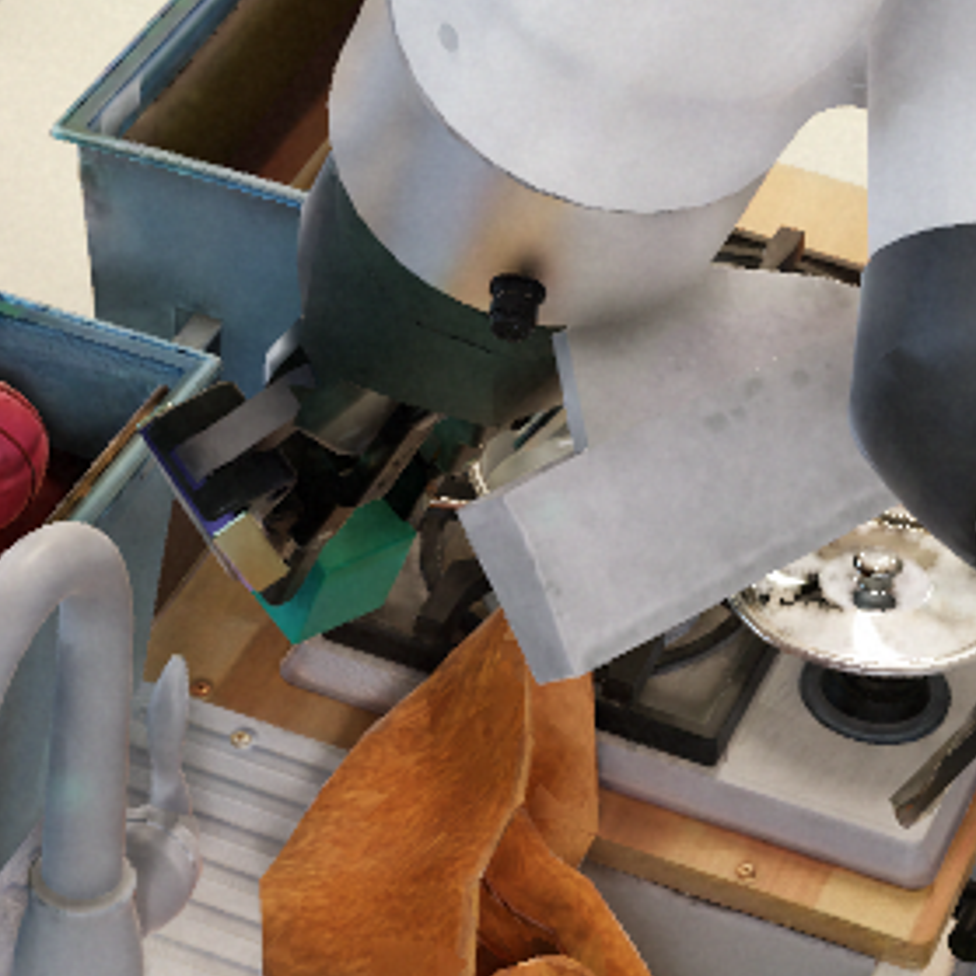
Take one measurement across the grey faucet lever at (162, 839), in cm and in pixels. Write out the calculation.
Real size ~ 6.8 cm
Endpoints: (151, 692), (169, 922)
Size in the image = sqrt((169 - 151)**2 + (922 - 692)**2) = 231 px
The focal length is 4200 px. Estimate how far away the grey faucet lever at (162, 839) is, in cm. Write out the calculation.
Depth = focal length * real size / size in the image = 4200 * 6.8 / 231 = 123.6 cm
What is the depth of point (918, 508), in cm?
75.5
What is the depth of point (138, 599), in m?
1.265
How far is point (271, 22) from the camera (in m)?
1.449
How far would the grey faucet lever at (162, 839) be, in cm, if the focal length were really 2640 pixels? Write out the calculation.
Depth = focal length * real size / size in the image = 2640 * 6.8 / 231 = 77.7 cm
